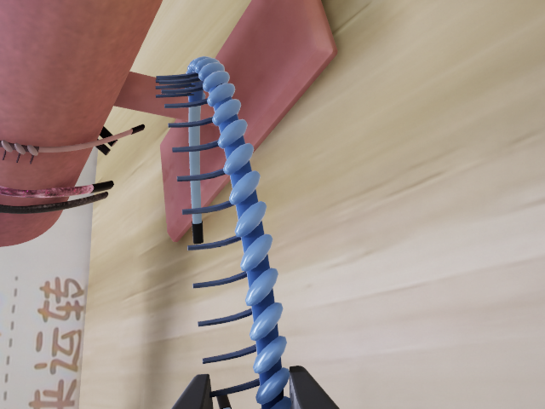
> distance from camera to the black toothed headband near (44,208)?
Roughly 386 mm.
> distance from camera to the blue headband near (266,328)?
Roughly 108 mm.
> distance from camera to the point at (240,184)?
Roughly 112 mm.
